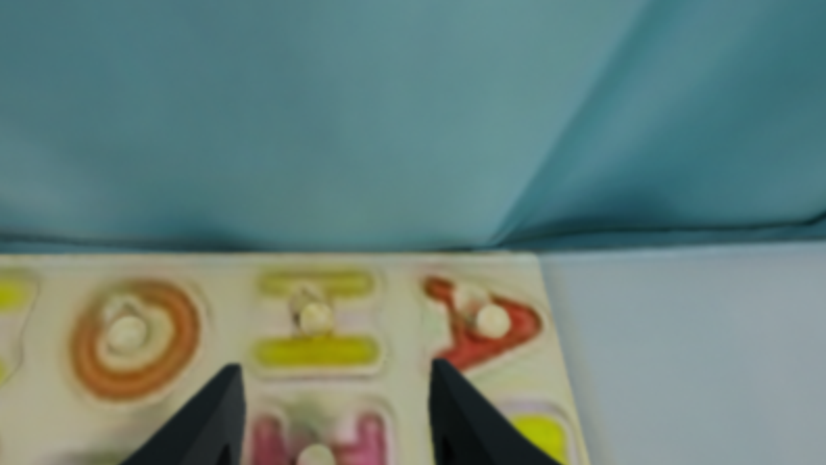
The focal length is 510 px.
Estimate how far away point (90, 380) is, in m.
0.147
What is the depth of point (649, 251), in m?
0.189
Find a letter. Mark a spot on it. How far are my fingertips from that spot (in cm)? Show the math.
Where the fingertips would meet: pixel (338, 384), depth: about 10.7 cm
Letter: pixel (472, 320), depth: about 16.4 cm
Forward = object depth - fingertip depth = 16.4 - 10.7 = 5.7 cm
Right of the fingertips: about 3.9 cm
Down from the fingertips: about 0.0 cm
Straight-line distance = sqrt(forward^2 + right^2 + down^2) = sqrt(5.7^2 + 3.9^2 + 0.0^2) = 6.9 cm
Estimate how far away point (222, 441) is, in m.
0.087
